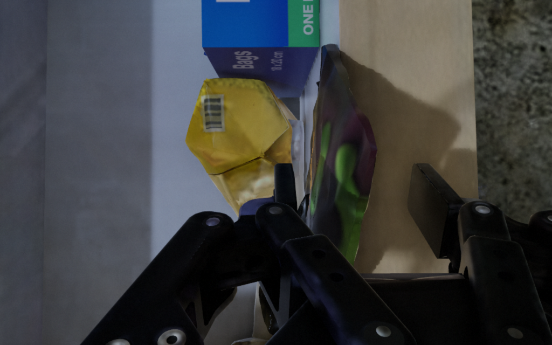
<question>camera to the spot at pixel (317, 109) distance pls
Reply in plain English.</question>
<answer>Approximately 0.204 m.</answer>
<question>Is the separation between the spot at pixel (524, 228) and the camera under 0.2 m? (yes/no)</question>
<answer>Yes</answer>
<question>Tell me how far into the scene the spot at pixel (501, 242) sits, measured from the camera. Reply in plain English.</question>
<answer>Depth: 0.100 m.</answer>
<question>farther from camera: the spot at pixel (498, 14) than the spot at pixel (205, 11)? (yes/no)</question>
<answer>Yes</answer>
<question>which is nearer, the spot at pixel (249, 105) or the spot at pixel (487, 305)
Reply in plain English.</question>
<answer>The spot at pixel (487, 305) is in front.</answer>
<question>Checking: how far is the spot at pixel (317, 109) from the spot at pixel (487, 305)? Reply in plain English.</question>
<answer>That's roughly 0.138 m.</answer>
